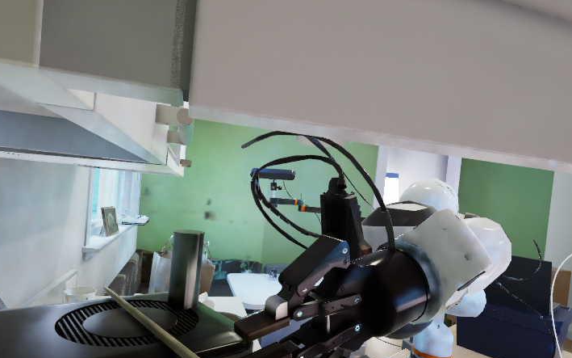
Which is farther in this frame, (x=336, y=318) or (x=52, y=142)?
(x=52, y=142)

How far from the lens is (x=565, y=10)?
11.9 centimetres

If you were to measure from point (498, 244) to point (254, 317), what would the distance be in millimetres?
294

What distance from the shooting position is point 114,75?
0.090 meters

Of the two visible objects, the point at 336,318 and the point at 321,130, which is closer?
the point at 321,130

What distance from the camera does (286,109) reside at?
100 mm

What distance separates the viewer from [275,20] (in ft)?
0.327

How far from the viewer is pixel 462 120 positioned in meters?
0.115

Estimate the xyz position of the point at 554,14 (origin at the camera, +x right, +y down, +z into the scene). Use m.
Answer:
(0.091, -0.055, 0.122)

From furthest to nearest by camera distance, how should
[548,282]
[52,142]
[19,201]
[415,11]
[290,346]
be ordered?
[548,282], [19,201], [52,142], [290,346], [415,11]

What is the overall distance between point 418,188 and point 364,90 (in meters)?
0.596

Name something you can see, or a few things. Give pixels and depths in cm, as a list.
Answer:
- dark metallic cylinder (189, 261): 36.8 cm
- cabinet door (331, 42): 10.4 cm
- wooden stick (161, 334): 28.2 cm

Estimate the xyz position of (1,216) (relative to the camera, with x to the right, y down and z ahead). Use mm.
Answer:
(-655, 89, 850)

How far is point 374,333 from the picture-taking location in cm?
31.5

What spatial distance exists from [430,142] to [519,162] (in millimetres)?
50

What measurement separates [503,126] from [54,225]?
1360mm

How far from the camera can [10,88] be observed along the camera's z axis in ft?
0.362

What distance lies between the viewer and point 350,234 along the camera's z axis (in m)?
0.393
